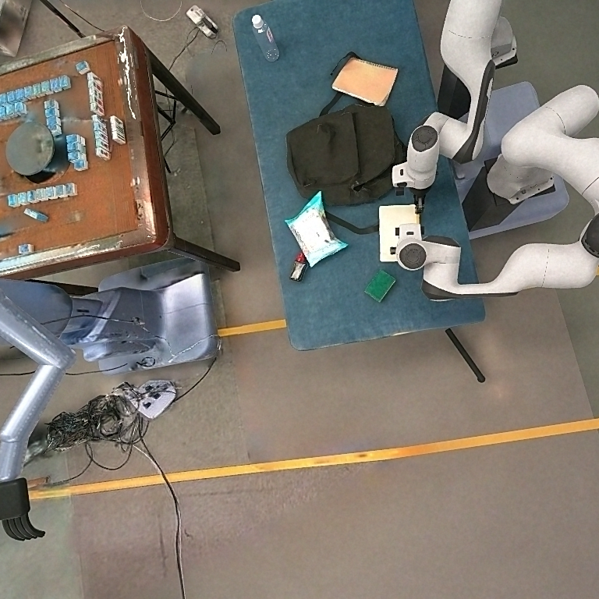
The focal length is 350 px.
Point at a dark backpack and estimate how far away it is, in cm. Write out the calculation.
Pixel: (339, 169)
Edge pixels: (299, 193), (392, 117)
Size in pixels = √((392 − 299)² + (193 − 117)²) = 120 px
True size ≈ 42.8 cm
Distance = focal length × true size / size in pixels = 350 × 42.8 / 120 = 124.8 cm
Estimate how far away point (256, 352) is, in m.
2.139
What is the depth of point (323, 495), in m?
2.030
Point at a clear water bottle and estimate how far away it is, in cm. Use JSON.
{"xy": [263, 33], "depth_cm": 125.6}
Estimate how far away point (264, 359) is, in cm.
213.0
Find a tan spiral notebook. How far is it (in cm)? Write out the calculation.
Pixel: (361, 80)
Edge pixels: (341, 69), (391, 88)
Size in pixels = √((391 − 341)² + (88 − 69)²) = 53 px
True size ≈ 20.9 cm
Distance = focal length × true size / size in pixels = 350 × 20.9 / 53 = 138.0 cm
